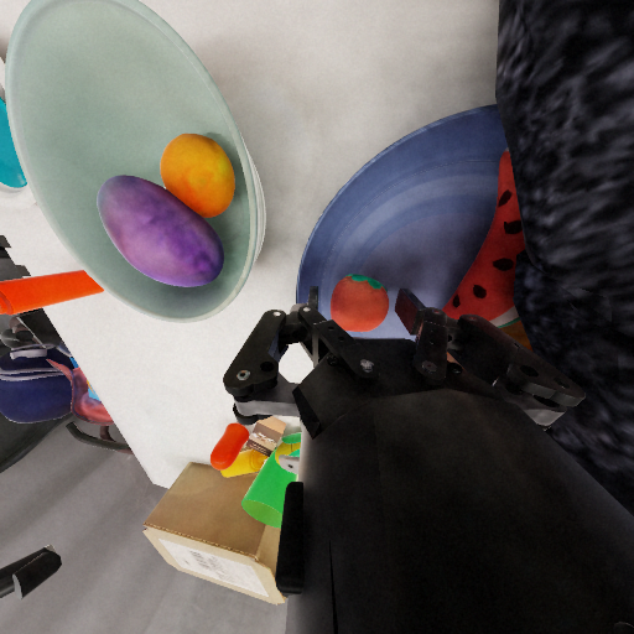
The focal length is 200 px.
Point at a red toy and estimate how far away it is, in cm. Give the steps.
Pixel: (230, 435)
Edge pixels: (218, 440), (239, 453)
Size in the image = sqrt((239 - 218)^2 + (453 - 440)^2) = 25 px
Actual size: about 3.9 cm
Distance = focal length * actual size / size in the image = 200 * 3.9 / 25 = 31.2 cm
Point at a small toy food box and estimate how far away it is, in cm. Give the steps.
Pixel: (273, 427)
Edge pixels: (254, 428), (278, 440)
Size in the image = sqrt((278 - 254)^2 + (440 - 428)^2) = 27 px
Actual size: about 4.3 cm
Distance = focal length * actual size / size in the image = 200 * 4.3 / 27 = 31.9 cm
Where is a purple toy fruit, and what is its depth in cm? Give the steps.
Pixel: (181, 249)
Edge pixels: (132, 265), (182, 201)
Size in the image = sqrt((182 - 132)^2 + (265 - 201)^2) = 81 px
Actual size: about 5.8 cm
Distance = focal length * actual size / size in the image = 200 * 5.8 / 81 = 14.3 cm
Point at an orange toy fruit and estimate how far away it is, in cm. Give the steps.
Pixel: (199, 187)
Edge pixels: (178, 199), (220, 147)
Size in the image = sqrt((220 - 178)^2 + (199 - 147)^2) = 67 px
Actual size: about 4.8 cm
Distance = focal length * actual size / size in the image = 200 * 4.8 / 67 = 14.3 cm
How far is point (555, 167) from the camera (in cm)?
8.2
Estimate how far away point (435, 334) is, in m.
0.097
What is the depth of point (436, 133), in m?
0.121
